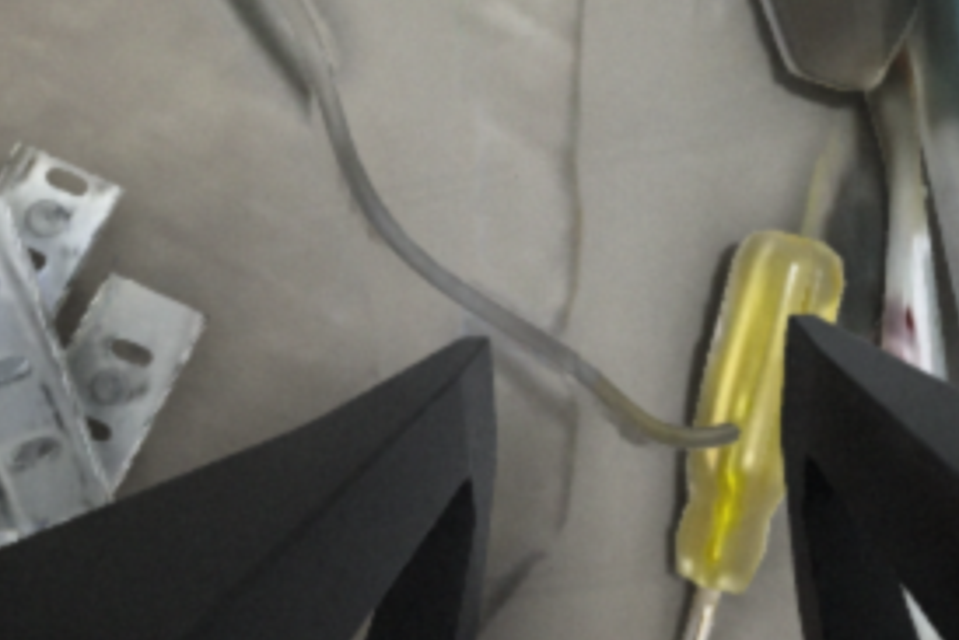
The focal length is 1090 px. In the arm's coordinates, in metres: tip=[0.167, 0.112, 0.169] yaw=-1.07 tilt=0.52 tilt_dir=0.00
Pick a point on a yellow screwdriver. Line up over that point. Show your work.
Yellow screwdriver: pixel (708, 550)
Spot straight below the gripper: (511, 313)
Error right in the image ≈ 0.032 m
Error up in the image ≈ -0.040 m
Image right, in the arm's axes = (cos(yaw), sin(yaw)) = (cos(-1.07), sin(-1.07)) = (0.480, -0.877)
Image up, in the arm's axes = (-sin(yaw), cos(yaw)) = (0.877, 0.480)
Move = error right * image right + error up * image up = 0.032 * (0.480, -0.877) + (-0.040) * (0.877, 0.480) = (-0.020, -0.047) m
New position = tip + move = (0.167, 0.112) + (-0.020, -0.047) = (0.147, 0.065) m
Distance to move = sqrt((-0.020)^2 + (-0.047)^2) = 0.051 m
Already lined up (within 0.02 m)? 0.051 >= 0.02, so no
